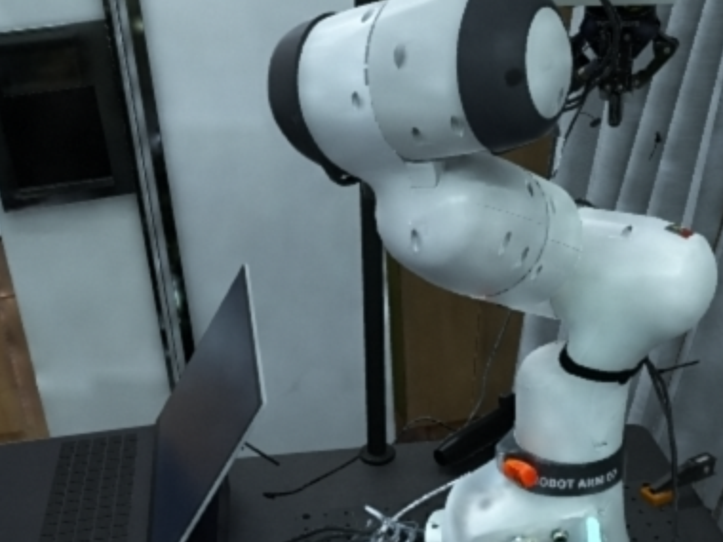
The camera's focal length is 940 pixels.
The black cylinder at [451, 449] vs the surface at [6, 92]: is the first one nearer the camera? yes
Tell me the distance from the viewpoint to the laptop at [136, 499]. 1.01 m
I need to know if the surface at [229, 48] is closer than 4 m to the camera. yes
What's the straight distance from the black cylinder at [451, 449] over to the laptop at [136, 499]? 0.44 m
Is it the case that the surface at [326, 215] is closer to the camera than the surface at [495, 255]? no
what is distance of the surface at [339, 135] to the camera 0.66 m
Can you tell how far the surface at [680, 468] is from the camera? 1.16 m
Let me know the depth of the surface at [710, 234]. 1.52 m
